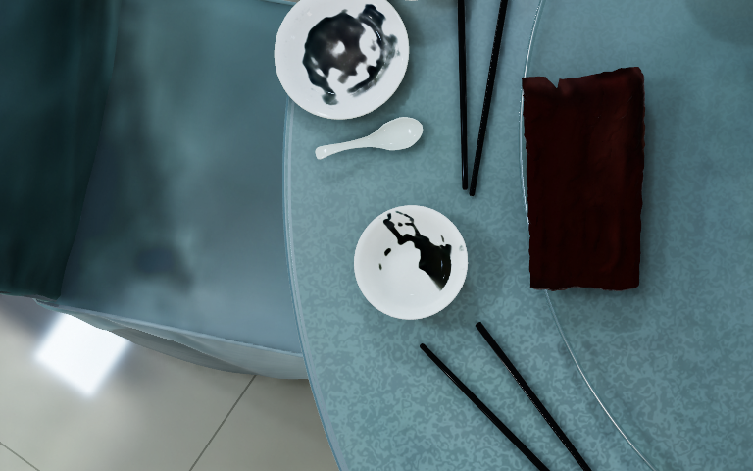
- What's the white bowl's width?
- Approximately 0.12 metres.
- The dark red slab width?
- Approximately 0.12 metres.
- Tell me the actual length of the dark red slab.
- Approximately 0.21 metres.
